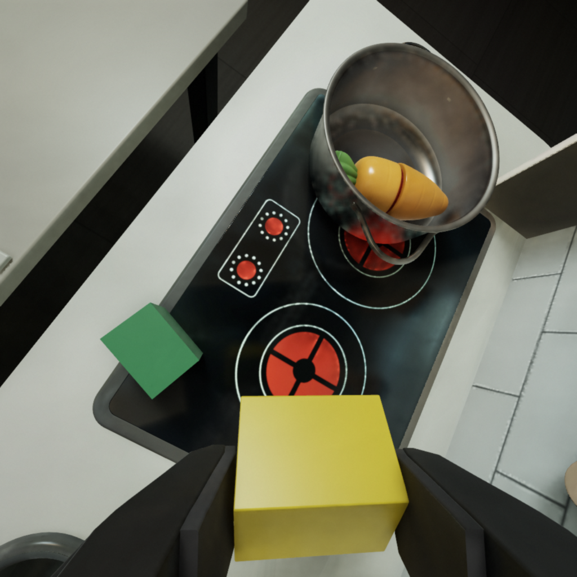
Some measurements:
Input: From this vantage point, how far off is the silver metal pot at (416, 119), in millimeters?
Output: 223
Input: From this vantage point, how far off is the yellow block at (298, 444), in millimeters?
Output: 72
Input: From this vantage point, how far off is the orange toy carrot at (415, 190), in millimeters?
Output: 184
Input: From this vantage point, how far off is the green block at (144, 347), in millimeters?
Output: 135
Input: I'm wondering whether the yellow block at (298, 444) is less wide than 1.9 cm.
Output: No
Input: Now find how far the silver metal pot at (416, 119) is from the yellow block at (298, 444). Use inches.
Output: 9.8
